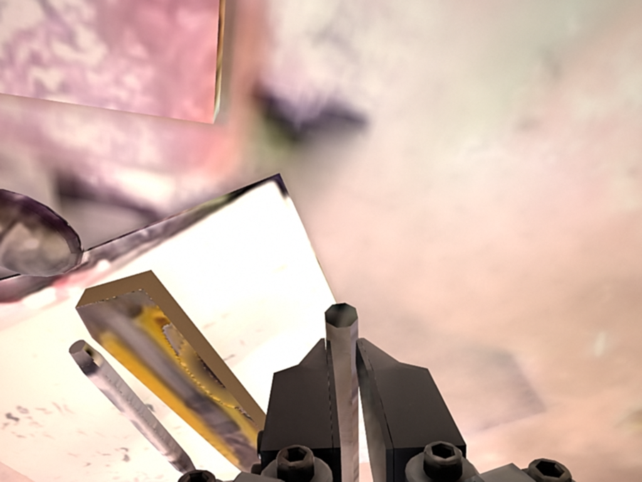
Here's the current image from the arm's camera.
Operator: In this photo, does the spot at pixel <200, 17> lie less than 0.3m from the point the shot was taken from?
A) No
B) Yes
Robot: B
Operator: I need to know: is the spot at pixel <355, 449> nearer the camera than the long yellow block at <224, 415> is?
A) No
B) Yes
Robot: B
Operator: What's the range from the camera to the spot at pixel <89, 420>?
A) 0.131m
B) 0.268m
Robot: B
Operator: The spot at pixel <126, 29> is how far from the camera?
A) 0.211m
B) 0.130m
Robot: B
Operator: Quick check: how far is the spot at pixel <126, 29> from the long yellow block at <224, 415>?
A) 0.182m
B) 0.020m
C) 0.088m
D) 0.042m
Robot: A
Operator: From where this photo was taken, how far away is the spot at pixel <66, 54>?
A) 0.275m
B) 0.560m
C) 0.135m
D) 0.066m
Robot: C
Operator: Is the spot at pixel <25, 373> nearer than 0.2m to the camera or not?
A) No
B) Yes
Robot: A
